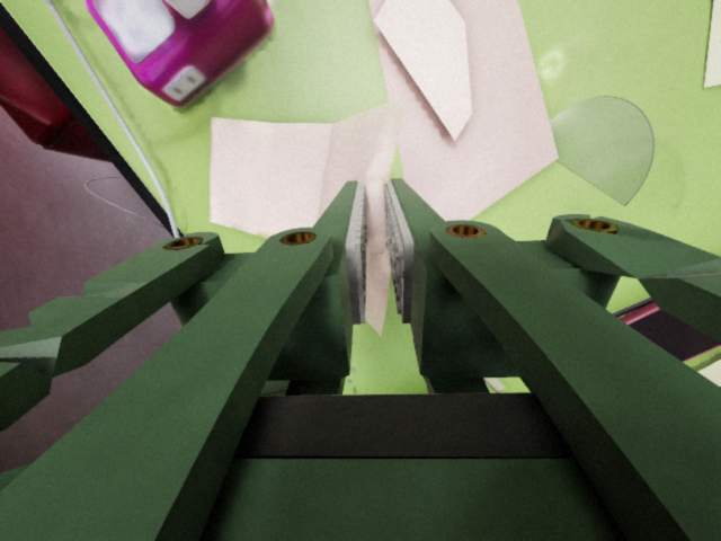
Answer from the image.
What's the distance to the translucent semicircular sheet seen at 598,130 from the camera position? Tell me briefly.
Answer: Around 198 mm.
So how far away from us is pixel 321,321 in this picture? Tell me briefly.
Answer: Roughly 46 mm from the viewpoint.
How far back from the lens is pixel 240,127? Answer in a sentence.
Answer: It's 207 mm away.
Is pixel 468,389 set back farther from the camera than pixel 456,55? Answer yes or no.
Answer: no
